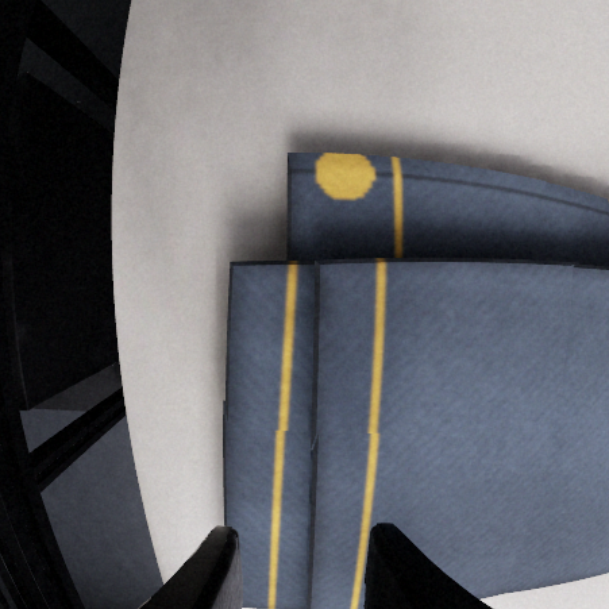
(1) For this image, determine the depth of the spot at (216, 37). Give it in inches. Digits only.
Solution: 4.1
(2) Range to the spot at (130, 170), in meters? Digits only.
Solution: 0.107
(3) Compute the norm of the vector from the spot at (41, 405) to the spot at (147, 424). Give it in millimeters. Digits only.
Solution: 695
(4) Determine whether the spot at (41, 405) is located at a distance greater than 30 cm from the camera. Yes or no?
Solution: yes
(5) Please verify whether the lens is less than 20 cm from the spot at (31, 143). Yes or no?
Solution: no
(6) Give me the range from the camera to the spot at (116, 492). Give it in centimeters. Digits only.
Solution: 88.2
